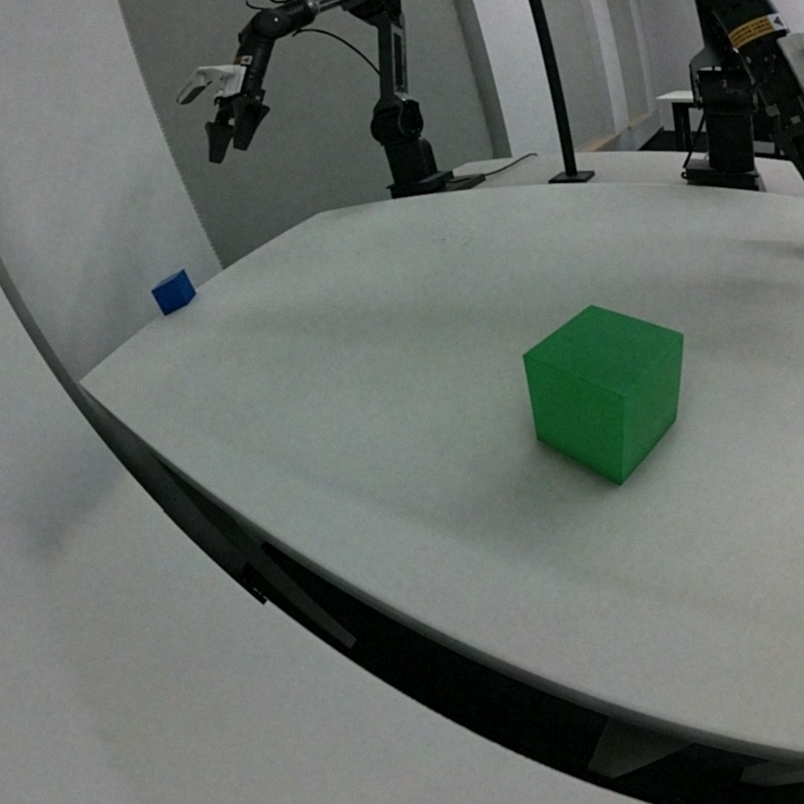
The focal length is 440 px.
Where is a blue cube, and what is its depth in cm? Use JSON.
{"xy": [167, 290], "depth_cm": 59.0}
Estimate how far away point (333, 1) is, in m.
0.51
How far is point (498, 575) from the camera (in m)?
0.16
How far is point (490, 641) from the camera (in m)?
0.14
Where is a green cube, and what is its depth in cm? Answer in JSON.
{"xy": [590, 385], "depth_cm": 15.8}
